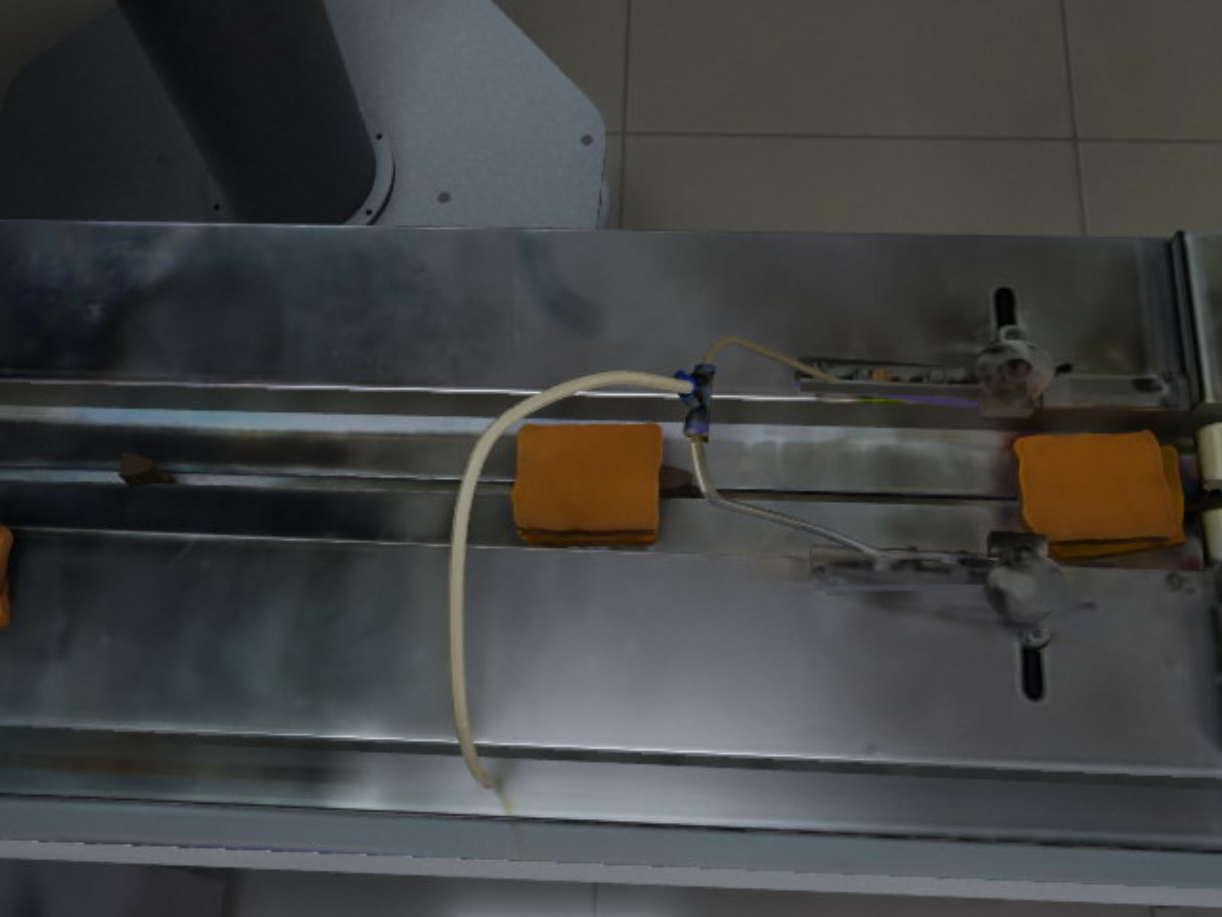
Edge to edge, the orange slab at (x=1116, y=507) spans 8.9 cm.
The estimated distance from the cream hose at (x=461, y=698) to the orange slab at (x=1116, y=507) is 41.5 cm.
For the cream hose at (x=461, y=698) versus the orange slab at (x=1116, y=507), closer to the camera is the cream hose.
